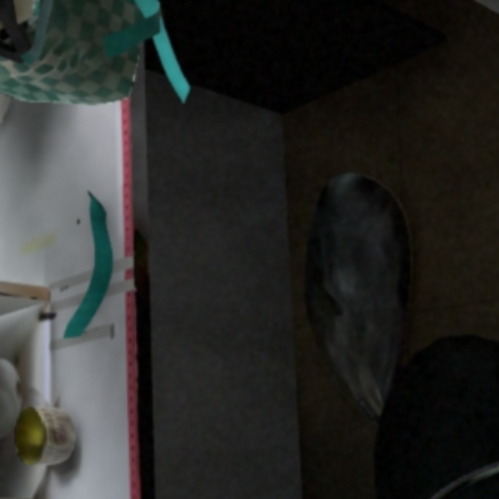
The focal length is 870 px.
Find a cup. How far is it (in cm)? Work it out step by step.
Pixel: (51, 430)
Opposite edges: (45, 407), (45, 464)
Span in pixels = 464 - 407 = 57 px
Real span ≈ 5.2 cm
Depth = focal length × real span / span in pixels = 870 × 5.2 / 57 = 79.4 cm
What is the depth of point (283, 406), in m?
1.574
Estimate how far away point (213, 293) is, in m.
1.507
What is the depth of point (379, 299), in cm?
140.9
